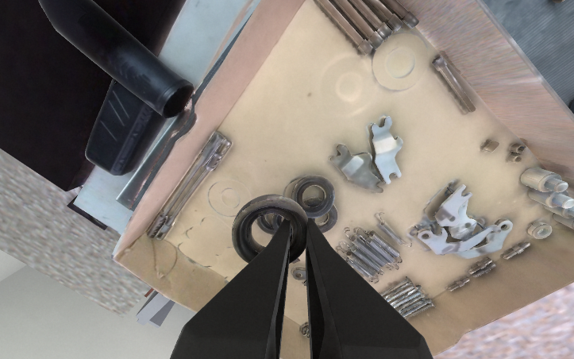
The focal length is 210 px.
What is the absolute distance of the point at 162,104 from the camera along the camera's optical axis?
17.4 centimetres

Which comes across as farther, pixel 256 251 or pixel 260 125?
pixel 260 125

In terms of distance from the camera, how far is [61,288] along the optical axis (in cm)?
121.3

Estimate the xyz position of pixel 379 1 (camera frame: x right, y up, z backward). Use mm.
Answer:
(70, 134, -156)

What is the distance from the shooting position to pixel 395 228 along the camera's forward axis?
23.7 centimetres

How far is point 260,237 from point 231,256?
5.1 centimetres

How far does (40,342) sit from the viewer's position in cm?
104.3

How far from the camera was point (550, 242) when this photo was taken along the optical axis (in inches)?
8.42

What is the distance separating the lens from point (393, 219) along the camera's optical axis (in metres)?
0.23

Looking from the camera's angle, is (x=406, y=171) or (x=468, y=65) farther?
(x=406, y=171)

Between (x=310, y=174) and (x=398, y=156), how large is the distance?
0.09 meters

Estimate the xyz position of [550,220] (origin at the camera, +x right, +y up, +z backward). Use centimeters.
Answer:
(28.1, -4.3, -21.8)

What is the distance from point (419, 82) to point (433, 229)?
0.522 ft

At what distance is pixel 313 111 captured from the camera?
0.20m

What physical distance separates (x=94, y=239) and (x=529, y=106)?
0.79 metres

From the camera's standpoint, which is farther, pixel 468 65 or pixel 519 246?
pixel 519 246

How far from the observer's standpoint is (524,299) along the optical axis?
209 mm
